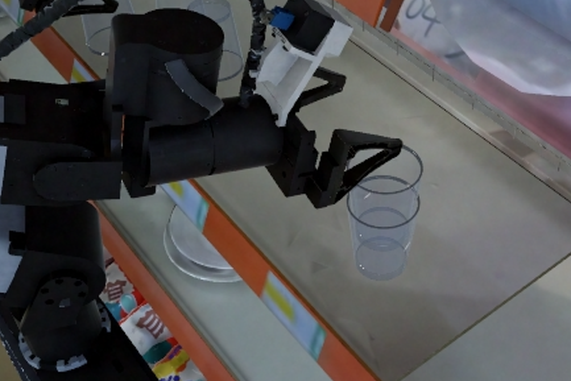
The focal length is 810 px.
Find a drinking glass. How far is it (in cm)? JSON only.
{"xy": [394, 243], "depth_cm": 73.5}
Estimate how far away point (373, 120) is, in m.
0.95
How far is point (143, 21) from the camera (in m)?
0.53
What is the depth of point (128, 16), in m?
0.53
